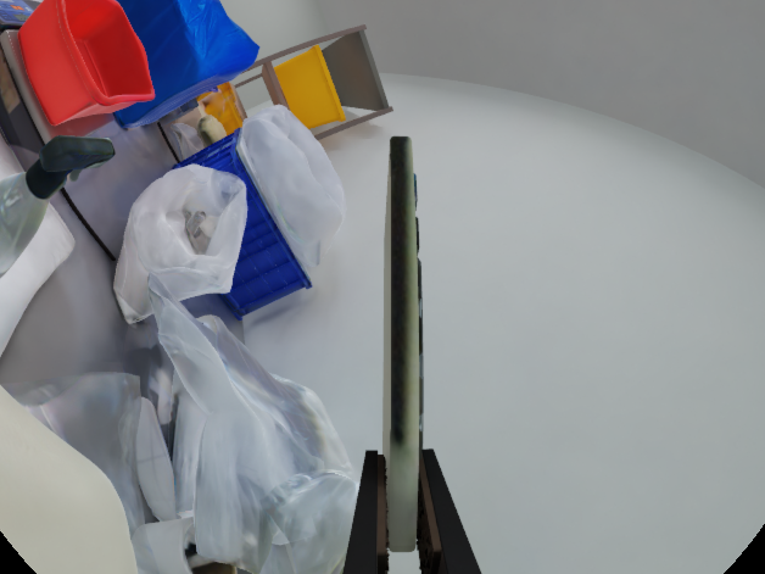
You point straight at the clear spray bottle located at <16, 204> after moving 29.3 cm left and 11.8 cm up.
The gripper's remaining advance to be level with the clear spray bottle located at <16, 204> is 4.1 cm.
